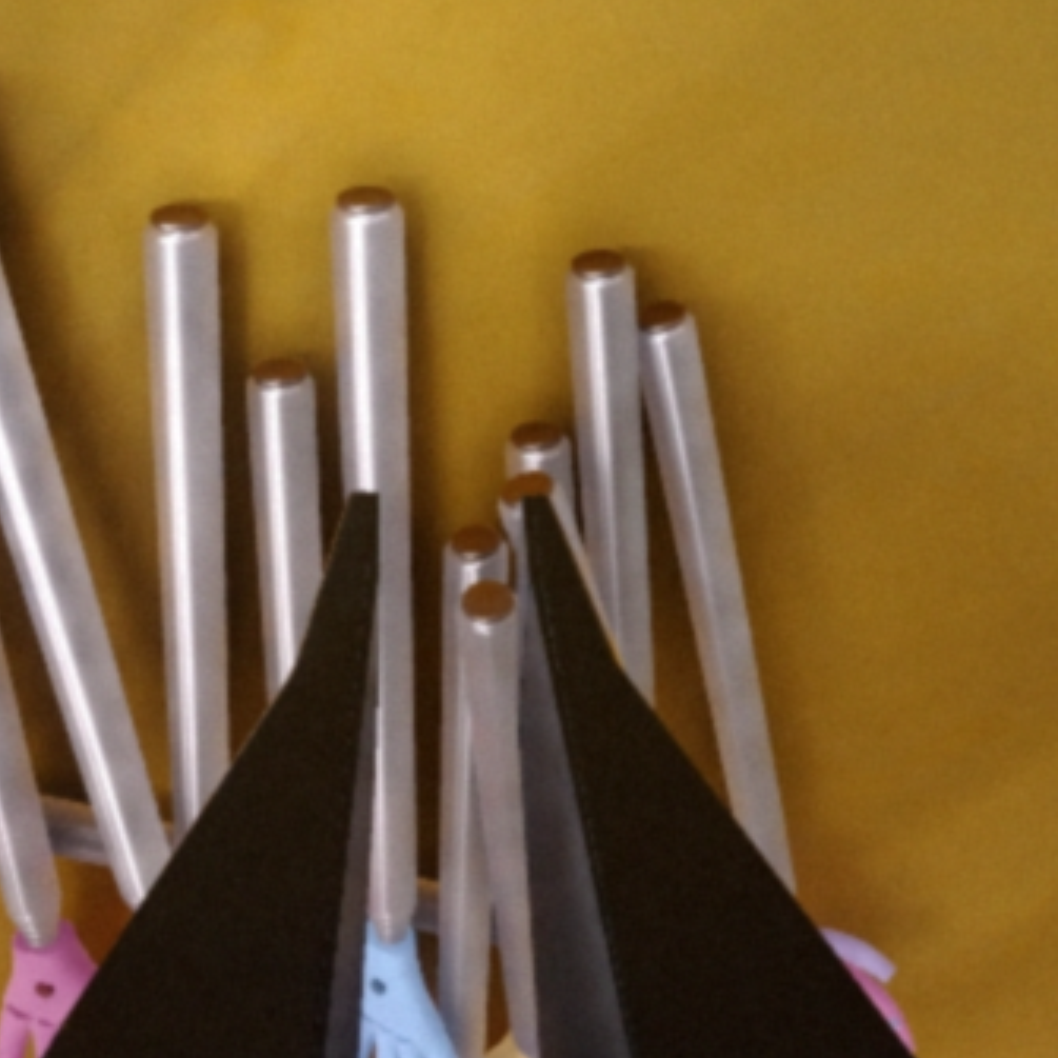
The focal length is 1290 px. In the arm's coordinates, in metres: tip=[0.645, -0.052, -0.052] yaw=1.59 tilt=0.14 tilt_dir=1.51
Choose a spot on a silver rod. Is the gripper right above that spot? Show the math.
Silver rod: at (620, 538)
Where the gripper would land: (406, 411)
Gap right in the image ≈ 0.032 m
Gap up in the image ≈ -0.024 m
Image right, in the arm's axes = (cos(yaw), sin(yaw)) = (cos(1.59), sin(1.59)) = (-0.019, 1.000)
Image up, in the arm's axes = (-sin(yaw), cos(yaw)) = (-1.000, -0.019)
Move = gap right × image right + gap up × image up = 0.032 × (-0.019, 1.000) + (-0.024) × (-1.000, -0.019) = (0.023, 0.032) m
New position = tip + move = (0.645, -0.052) + (0.023, 0.032) = (0.668, -0.020) m
Distance to move = √(0.023² + 0.032²) = 0.039 m
Lined up (within 0.02 m)? 0.039 ≥ 0.02, so no
